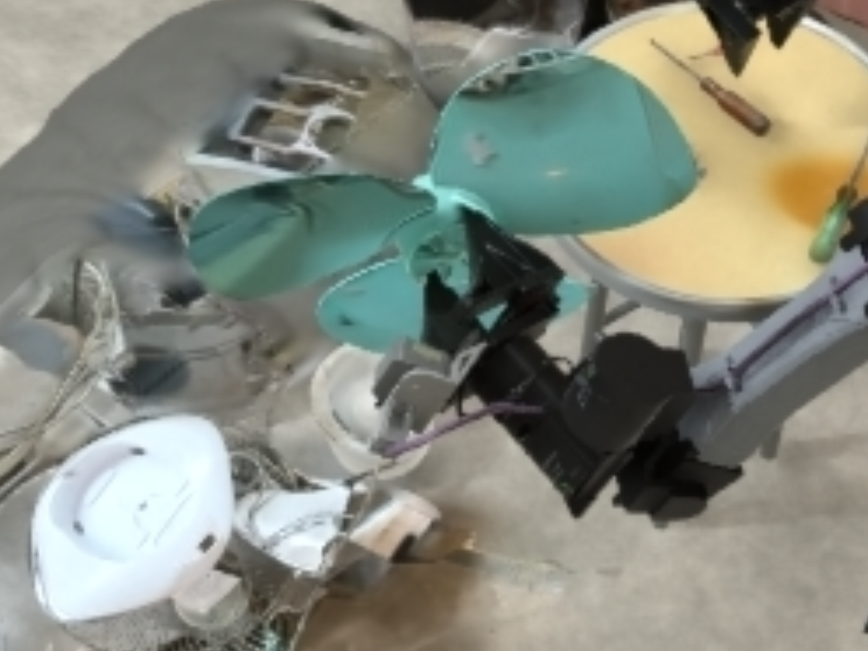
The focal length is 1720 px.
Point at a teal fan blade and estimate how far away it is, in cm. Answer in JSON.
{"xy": [551, 124], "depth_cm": 120.2}
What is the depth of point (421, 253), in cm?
123.6
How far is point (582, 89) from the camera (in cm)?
119.1
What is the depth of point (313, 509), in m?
2.008
